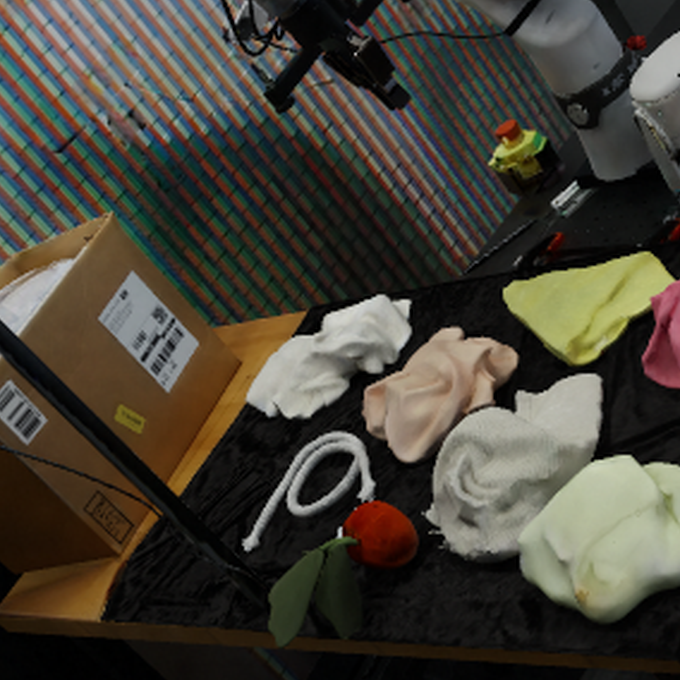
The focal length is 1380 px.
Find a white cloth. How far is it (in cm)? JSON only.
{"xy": [499, 456], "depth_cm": 142.0}
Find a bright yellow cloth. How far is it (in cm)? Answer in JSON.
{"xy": [575, 314], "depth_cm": 160.6}
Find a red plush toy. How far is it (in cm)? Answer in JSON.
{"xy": [389, 547], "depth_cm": 146.2}
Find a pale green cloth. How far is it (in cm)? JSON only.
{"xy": [659, 508], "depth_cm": 125.4}
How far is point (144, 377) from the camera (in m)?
1.99
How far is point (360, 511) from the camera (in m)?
1.48
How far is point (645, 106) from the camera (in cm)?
170.3
